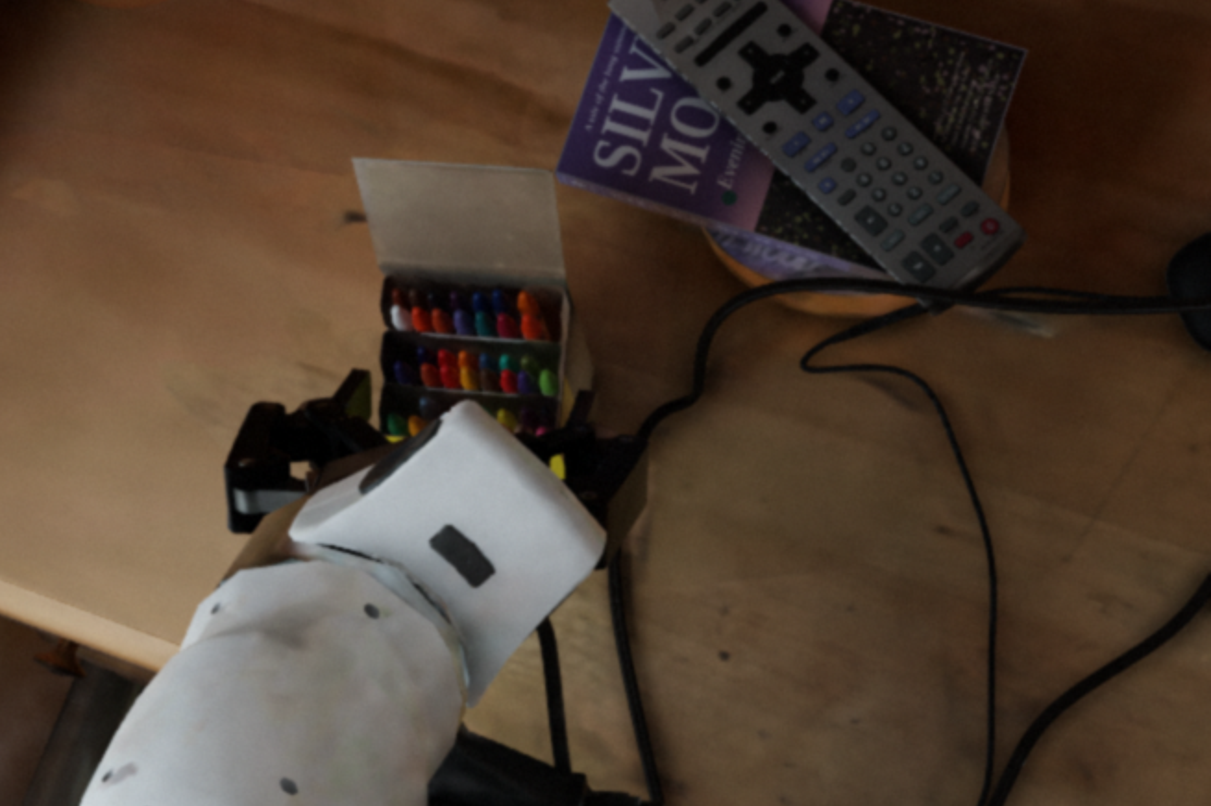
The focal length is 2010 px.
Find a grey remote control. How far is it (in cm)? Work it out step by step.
Location: (705, 8)
Edge pixels: (774, 165), (859, 75)
Span in pixels = √((859 - 774)² + (165 - 75)²) = 124 px
Real span ≈ 5.1 cm
Depth = focal length · real span / span in pixels = 2010 · 5.1 / 124 = 82.7 cm
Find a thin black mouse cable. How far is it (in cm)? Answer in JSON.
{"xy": [860, 331], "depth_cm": 85.9}
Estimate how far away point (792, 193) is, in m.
0.807
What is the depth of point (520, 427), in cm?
78.0
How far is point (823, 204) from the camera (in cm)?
79.2
